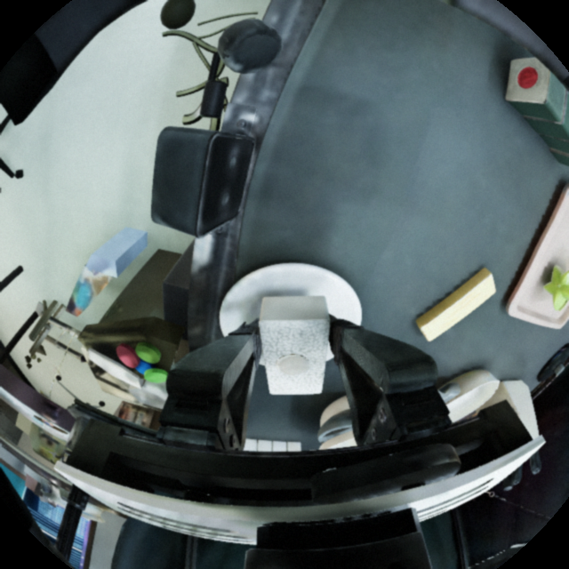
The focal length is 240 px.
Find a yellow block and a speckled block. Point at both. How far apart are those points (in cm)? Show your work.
Yellow block: pixel (469, 300), depth ≈ 15.6 cm
Speckled block: pixel (300, 341), depth ≈ 12.9 cm
Gap in the image plane ≈ 14.0 cm
Depth gap = 15.6 − 12.9 = 2.7 cm
Straight-line distance = √(gap in the image plane² + depth gap²) = √(14.0² + 2.7²) = 14.3 cm
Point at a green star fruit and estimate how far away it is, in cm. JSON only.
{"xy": [558, 293], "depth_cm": 12.9}
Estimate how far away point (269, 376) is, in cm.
14.8
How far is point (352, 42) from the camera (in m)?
0.08
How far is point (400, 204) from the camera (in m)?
0.13
